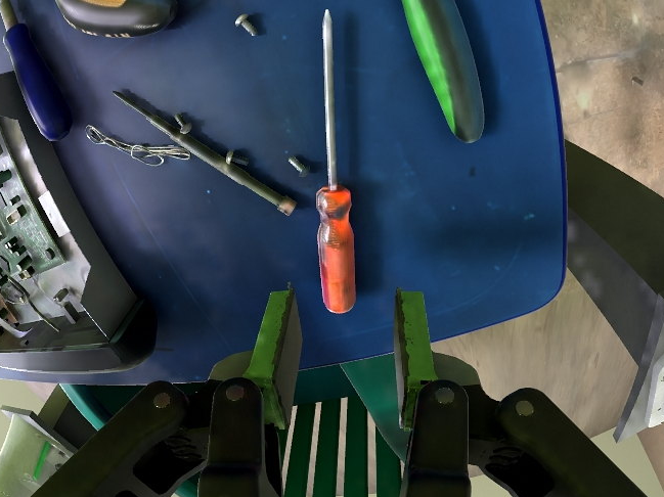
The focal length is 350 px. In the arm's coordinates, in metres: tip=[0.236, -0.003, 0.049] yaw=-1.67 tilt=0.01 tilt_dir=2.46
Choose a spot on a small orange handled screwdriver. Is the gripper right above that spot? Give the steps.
Small orange handled screwdriver: pixel (336, 241)
Going straight down, the gripper lands at: (350, 260)
Gap right in the picture ≈ -0.005 m
Gap up in the picture ≈ 0.012 m
Picture right, in the arm's axes = (cos(yaw), sin(yaw)) = (cos(-1.67), sin(-1.67)) = (-0.099, -0.995)
Picture up, in the arm's axes = (-sin(yaw), cos(yaw)) = (0.995, -0.099)
Move = gap right × picture right + gap up × picture up = -0.005 × (-0.099, -0.995) + 0.012 × (0.995, -0.099) = (0.012, 0.004) m
New position = tip + move = (0.236, -0.003) + (0.012, 0.004) = (0.248, 0.001) m
Length of the move = √(0.012² + 0.004²) = 0.013 m
Lined up (within 0.02 m)? 0.013 < 0.02, so yes
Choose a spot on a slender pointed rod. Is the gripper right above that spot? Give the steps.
Slender pointed rod: pixel (169, 129)
Going straight down, the gripper lands at: (350, 260)
Gap right in the picture ≈ -0.075 m
Gap up in the picture ≈ 0.057 m
Picture right, in the arm's axes = (cos(yaw), sin(yaw)) = (cos(-1.67), sin(-1.67)) = (-0.099, -0.995)
Picture up, in the arm's axes = (-sin(yaw), cos(yaw)) = (0.995, -0.099)
Move = gap right × picture right + gap up × picture up = -0.075 × (-0.099, -0.995) + 0.057 × (0.995, -0.099) = (0.064, 0.069) m
New position = tip + move = (0.236, -0.003) + (0.064, 0.069) = (0.300, 0.066) m
Length of the move = √(0.064² + 0.069²) = 0.094 m
Lined up (within 0.02 m)? 0.094 ≥ 0.02, so no
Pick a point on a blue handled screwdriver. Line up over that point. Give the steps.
Blue handled screwdriver: pixel (39, 104)
Going straight down, the gripper lands at: (350, 260)
Gap right in the picture ≈ -0.142 m
Gap up in the picture ≈ 0.079 m
Picture right, in the arm's axes = (cos(yaw), sin(yaw)) = (cos(-1.67), sin(-1.67)) = (-0.099, -0.995)
Picture up, in the arm's axes = (-sin(yaw), cos(yaw)) = (0.995, -0.099)
Move = gap right × picture right + gap up × picture up = -0.142 × (-0.099, -0.995) + 0.079 × (0.995, -0.099) = (0.093, 0.133) m
New position = tip + move = (0.236, -0.003) + (0.093, 0.133) = (0.329, 0.130) m
Length of the move = √(0.093² + 0.133²) = 0.162 m
Already lined up (within 0.02 m)? 0.162 ≥ 0.02, so no
